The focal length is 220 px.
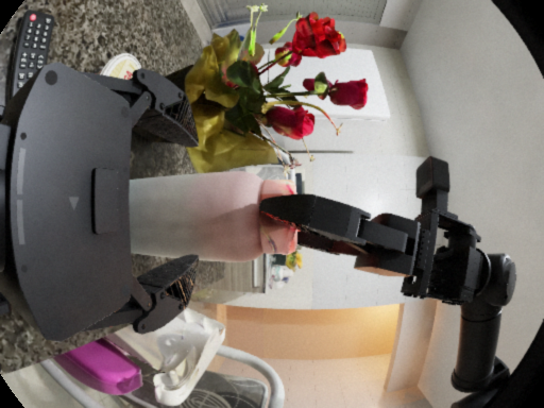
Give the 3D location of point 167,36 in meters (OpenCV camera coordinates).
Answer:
(-0.233, -0.373, 0.354)

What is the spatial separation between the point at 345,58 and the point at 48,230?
6.205ft

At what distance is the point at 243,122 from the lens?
0.960ft

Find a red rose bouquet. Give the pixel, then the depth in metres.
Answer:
(222, 91), 0.256 metres

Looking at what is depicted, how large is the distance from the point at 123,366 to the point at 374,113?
1666mm

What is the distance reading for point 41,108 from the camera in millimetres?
31

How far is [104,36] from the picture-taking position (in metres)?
0.195

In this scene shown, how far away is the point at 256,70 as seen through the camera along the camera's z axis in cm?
25.6

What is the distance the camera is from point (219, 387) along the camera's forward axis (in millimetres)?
316

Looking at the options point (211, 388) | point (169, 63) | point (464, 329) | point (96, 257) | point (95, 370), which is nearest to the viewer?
point (96, 257)

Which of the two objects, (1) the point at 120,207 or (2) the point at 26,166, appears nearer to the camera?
(2) the point at 26,166

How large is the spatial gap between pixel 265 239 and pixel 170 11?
549 millimetres

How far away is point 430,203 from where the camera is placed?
221 millimetres

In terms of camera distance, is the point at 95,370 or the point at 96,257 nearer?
the point at 96,257

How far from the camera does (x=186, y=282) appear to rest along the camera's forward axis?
5.60 inches

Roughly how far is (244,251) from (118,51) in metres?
0.367

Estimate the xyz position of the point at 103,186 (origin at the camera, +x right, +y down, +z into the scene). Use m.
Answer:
(-0.054, -0.006, 0.056)

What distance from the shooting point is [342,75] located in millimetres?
1380
